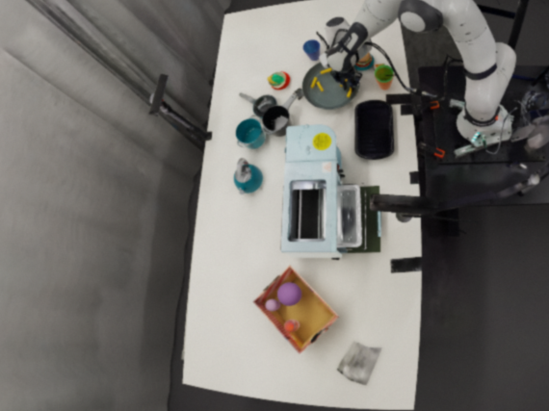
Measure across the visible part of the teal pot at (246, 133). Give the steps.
Real size ≈ 13.6 cm
Edge pixels: (250, 116), (250, 149)
Apparent size = 149 - 116 = 33 px
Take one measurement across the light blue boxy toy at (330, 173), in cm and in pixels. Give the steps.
Real size ≈ 44.2 cm
Edge pixels: (330, 128), (330, 257)
Apparent size = 257 - 128 = 129 px
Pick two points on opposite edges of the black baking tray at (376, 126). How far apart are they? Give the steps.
Real size ≈ 15.2 cm
Edge pixels: (354, 129), (392, 129)
Apparent size = 392 - 354 = 38 px
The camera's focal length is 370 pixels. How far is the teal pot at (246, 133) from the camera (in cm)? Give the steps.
Distance = focal length * real size / apparent size = 370 * 13.6 / 33 = 152.5 cm
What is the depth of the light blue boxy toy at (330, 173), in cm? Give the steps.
Distance = focal length * real size / apparent size = 370 * 44.2 / 129 = 126.8 cm
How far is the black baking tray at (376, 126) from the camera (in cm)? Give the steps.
Distance = focal length * real size / apparent size = 370 * 15.2 / 38 = 148.0 cm
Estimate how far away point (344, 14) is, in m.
1.693
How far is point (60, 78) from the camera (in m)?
1.384
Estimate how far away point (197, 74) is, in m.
2.487
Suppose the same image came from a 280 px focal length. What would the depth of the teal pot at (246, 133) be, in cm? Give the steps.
Distance = focal length * real size / apparent size = 280 * 13.6 / 33 = 115.4 cm
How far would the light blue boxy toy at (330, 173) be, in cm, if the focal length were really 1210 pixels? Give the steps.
Distance = focal length * real size / apparent size = 1210 * 44.2 / 129 = 414.6 cm
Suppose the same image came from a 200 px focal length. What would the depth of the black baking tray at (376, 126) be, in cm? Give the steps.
Distance = focal length * real size / apparent size = 200 * 15.2 / 38 = 80.0 cm
